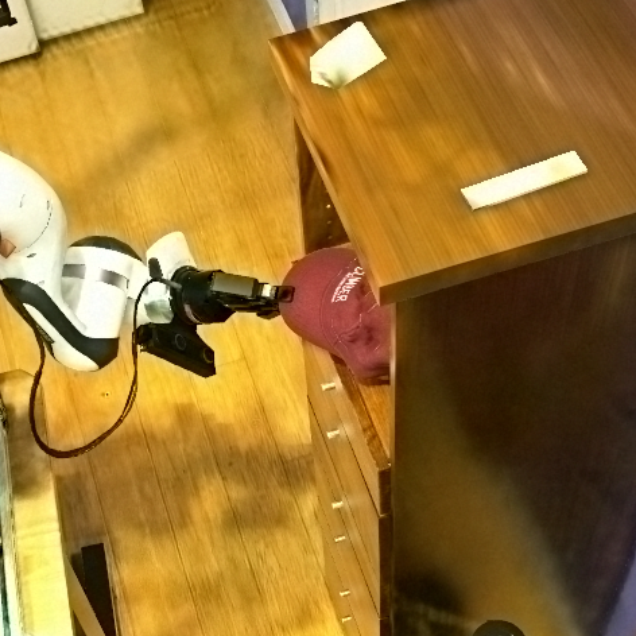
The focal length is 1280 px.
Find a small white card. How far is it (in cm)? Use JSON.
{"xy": [355, 54], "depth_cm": 136.4}
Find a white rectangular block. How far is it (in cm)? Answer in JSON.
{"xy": [507, 182], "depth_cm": 127.1}
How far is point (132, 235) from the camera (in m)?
3.226
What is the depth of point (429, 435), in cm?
149.8
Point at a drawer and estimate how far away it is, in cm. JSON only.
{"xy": [355, 418], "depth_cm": 161.1}
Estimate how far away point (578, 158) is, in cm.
127.7
